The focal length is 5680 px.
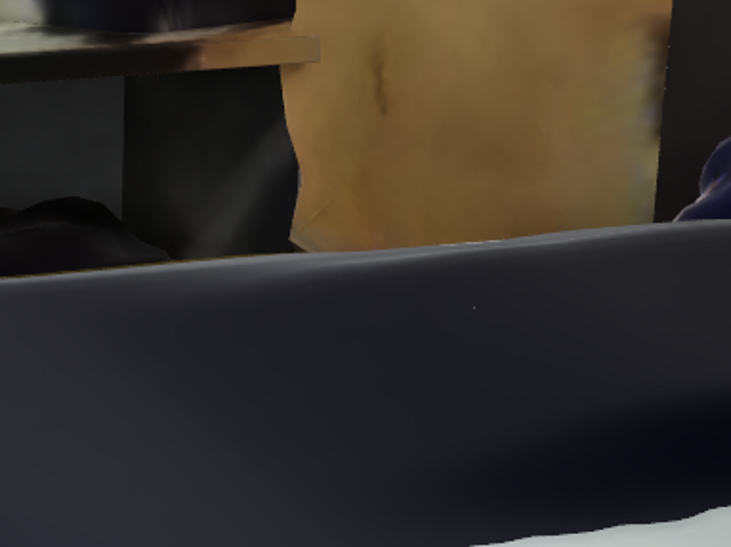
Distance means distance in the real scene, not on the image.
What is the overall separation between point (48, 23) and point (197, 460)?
1.382 m

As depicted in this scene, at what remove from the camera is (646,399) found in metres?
4.204

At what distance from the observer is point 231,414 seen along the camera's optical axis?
13.892 feet

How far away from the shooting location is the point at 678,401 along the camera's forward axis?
13.769 ft

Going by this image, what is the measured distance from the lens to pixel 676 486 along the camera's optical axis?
4.085 m

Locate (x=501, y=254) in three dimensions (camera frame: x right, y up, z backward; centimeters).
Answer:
(10.9, 1.5, -456.3)

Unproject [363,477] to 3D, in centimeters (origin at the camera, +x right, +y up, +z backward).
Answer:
(-0.1, -14.7, -409.1)

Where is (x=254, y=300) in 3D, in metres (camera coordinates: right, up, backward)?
(-0.088, -0.021, -4.493)

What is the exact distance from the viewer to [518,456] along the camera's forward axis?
4.112 metres

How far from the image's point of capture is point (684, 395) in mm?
4208

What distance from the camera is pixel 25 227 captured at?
5.722 meters

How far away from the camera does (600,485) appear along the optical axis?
13.365 ft

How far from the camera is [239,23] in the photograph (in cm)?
546.9
